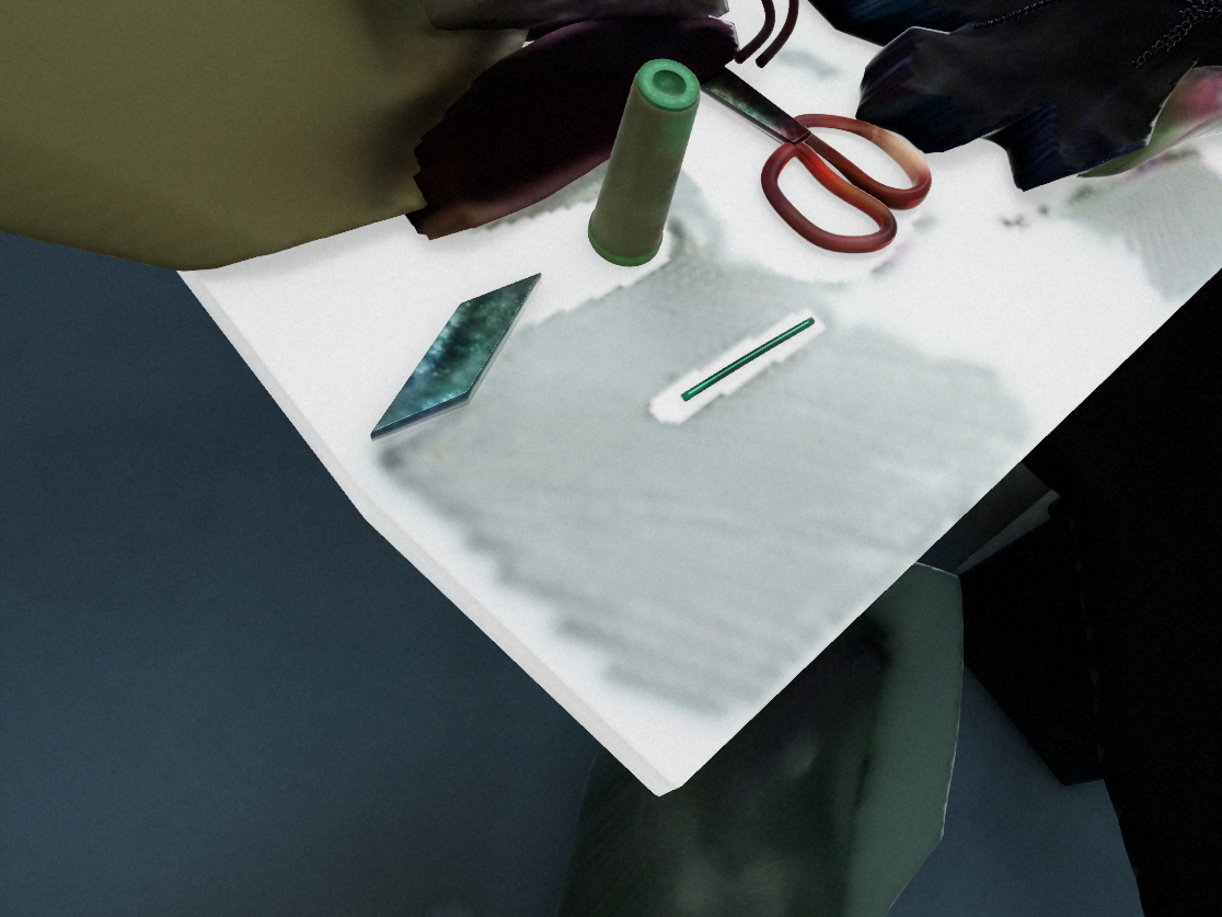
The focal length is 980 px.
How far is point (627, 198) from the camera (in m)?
0.502
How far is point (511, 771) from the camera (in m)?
1.132
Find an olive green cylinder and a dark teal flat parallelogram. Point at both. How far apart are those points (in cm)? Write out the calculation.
Olive green cylinder: at (652, 179), depth ≈ 48.8 cm
Dark teal flat parallelogram: at (460, 339), depth ≈ 49.3 cm
Gap across the image ≈ 12.5 cm
Depth gap = 49.3 - 48.8 = 0.5 cm
Straight-line distance = √(gap across the image² + depth gap²) = √(12.5² + 0.5²) = 12.5 cm
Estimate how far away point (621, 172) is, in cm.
49.1
